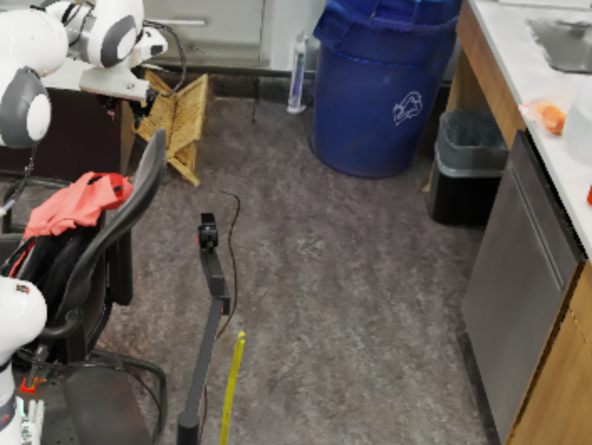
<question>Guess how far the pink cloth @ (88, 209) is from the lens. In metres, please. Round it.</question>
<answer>2.1 metres</answer>
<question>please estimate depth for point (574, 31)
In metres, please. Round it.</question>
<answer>3.3 metres</answer>
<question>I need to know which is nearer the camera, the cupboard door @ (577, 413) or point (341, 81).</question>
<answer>the cupboard door @ (577, 413)</answer>
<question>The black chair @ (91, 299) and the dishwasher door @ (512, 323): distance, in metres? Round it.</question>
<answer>1.2 metres</answer>
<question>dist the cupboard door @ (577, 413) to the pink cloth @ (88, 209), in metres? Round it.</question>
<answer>1.3 metres</answer>
